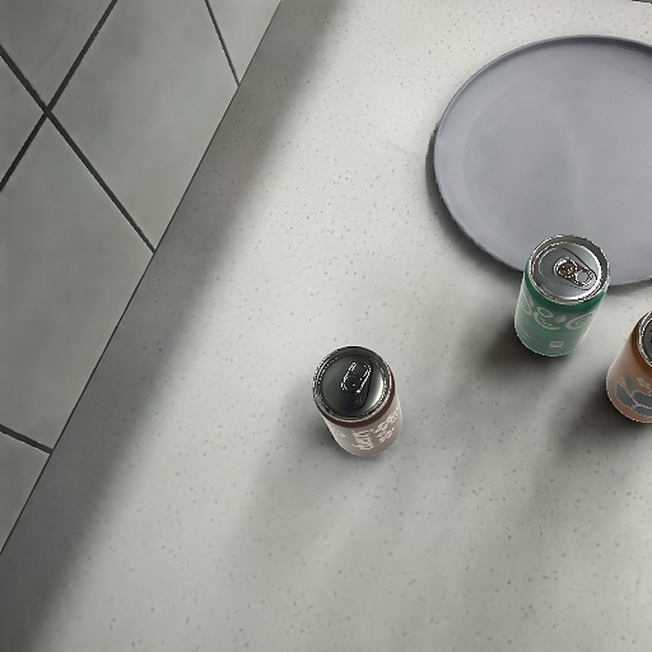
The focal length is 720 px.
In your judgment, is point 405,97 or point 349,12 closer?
point 405,97

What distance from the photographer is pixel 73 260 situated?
22.36 inches

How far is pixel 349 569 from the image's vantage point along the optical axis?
54.3cm

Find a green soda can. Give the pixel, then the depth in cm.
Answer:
[562,264], 50.2 cm

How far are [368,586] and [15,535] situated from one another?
11.55 inches

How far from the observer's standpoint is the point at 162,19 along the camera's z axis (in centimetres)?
58.9

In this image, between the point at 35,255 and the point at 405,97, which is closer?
the point at 35,255

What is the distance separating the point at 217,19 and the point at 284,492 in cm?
43.2

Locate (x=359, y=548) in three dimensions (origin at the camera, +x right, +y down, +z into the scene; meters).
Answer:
(0.026, 0.169, 0.548)

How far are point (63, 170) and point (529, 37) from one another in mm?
467

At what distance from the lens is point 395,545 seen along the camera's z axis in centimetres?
54.5

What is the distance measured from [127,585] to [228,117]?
0.451 meters

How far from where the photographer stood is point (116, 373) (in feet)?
2.094

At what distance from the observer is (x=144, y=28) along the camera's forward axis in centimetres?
57.1

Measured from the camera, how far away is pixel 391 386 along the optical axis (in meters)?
0.486

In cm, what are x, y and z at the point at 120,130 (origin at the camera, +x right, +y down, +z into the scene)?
(-16.5, -15.6, 57.7)

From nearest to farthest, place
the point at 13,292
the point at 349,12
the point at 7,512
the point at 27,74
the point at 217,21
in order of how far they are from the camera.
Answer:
the point at 27,74, the point at 13,292, the point at 7,512, the point at 217,21, the point at 349,12

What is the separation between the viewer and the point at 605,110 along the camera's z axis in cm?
66.3
